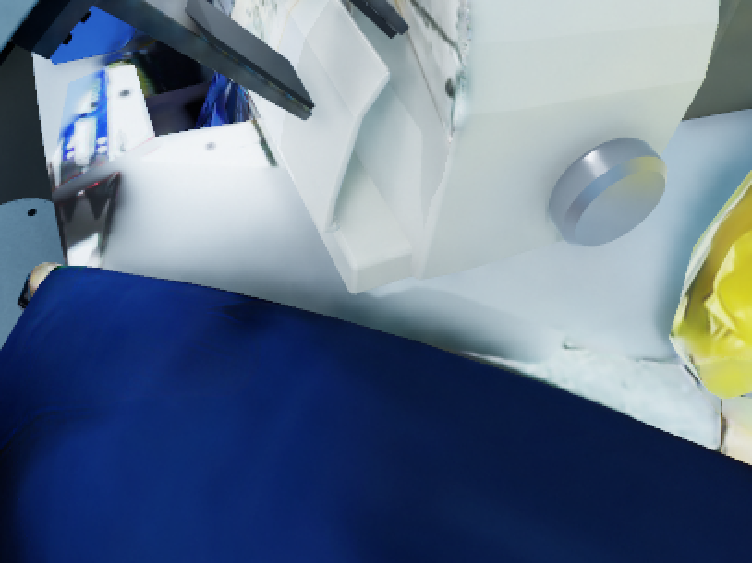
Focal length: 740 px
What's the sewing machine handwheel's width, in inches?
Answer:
1.9
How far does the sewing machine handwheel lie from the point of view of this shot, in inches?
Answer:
10.6
